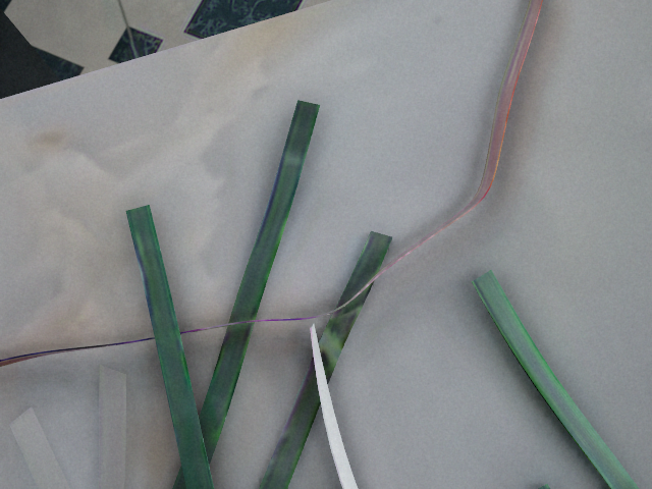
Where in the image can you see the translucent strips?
[26,427]

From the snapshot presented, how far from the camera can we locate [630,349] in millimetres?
236

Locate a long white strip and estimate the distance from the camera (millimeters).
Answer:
[340, 457], 222 millimeters

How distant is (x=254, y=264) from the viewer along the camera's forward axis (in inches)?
9.64

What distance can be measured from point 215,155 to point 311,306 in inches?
2.88

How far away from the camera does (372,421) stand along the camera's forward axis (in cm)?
23.2

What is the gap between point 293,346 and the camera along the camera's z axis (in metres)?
0.239

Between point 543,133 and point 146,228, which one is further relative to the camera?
point 543,133

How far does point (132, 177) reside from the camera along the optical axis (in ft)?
0.846

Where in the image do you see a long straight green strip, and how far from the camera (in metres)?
(153, 284), 0.232 metres

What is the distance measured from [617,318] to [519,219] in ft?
0.169

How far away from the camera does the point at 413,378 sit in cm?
23.5

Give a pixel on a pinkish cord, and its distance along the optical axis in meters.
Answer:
(509, 87), 0.256 meters

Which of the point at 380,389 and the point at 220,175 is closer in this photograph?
the point at 380,389

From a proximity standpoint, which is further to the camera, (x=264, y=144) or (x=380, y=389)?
(x=264, y=144)

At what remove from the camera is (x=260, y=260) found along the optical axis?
245 mm

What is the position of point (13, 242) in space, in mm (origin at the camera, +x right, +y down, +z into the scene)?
(-123, -1, 252)

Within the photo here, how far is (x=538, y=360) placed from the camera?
22.9cm

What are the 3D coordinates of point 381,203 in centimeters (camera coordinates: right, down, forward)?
(2.2, -1.6, 25.3)

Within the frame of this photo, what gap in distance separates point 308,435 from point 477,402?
0.062 meters

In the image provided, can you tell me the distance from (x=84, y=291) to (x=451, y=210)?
0.146 metres
